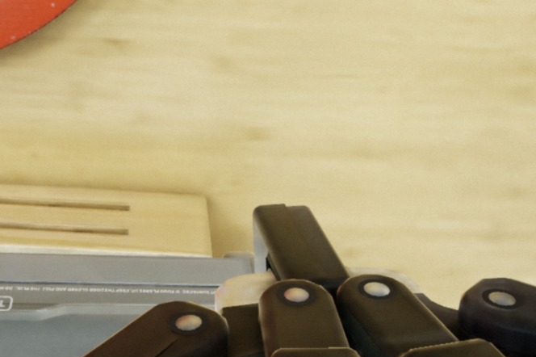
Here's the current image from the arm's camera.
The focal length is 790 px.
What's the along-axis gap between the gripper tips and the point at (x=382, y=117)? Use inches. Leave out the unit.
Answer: 10.3
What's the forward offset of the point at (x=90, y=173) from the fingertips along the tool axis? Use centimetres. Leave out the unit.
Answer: 27.4
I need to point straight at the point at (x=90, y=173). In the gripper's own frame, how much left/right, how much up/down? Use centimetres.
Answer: left 5.0, then down 8.2
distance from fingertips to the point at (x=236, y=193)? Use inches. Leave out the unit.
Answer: 11.4
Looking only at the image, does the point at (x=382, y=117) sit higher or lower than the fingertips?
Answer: Higher
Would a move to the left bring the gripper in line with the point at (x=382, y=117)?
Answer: No
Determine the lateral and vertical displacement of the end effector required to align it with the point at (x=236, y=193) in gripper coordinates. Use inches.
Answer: right 1.4, then down 3.8
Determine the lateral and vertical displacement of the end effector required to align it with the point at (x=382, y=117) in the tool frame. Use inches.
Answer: right 4.4, then down 1.9
